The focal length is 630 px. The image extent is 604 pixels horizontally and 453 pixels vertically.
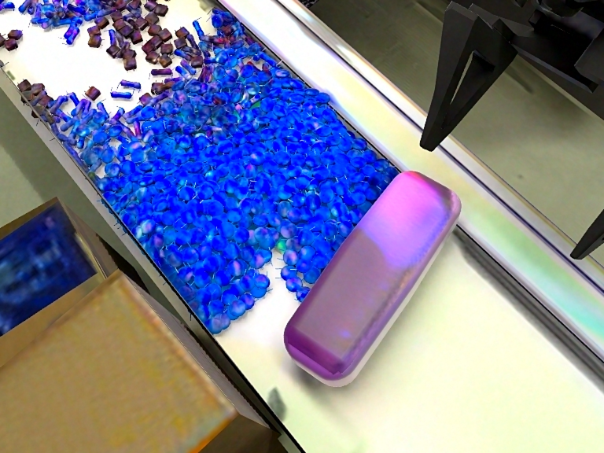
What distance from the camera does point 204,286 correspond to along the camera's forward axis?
17.46 inches

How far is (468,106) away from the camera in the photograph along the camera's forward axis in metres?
0.37

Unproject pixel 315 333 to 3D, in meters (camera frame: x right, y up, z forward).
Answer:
(0.008, -0.065, 0.387)

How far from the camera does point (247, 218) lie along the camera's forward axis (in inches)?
18.04

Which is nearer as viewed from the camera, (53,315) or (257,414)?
(257,414)

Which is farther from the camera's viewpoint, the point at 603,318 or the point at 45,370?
the point at 603,318

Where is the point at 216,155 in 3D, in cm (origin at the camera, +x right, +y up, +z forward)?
(-6.5, 5.4, 48.2)

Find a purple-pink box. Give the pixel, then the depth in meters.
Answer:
(400, 258), 0.403 meters

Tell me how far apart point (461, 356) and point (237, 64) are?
0.955 feet

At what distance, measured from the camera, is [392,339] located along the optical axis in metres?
0.43

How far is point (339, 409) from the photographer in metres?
0.42

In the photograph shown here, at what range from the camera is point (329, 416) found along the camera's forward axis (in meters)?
0.42

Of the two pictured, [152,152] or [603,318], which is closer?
[603,318]

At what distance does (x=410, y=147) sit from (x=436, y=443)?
0.701ft

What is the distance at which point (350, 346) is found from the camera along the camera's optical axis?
1.253ft

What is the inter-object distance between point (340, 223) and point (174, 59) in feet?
0.69

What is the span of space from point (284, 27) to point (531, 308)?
0.30 m

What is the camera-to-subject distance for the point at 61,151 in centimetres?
51.5
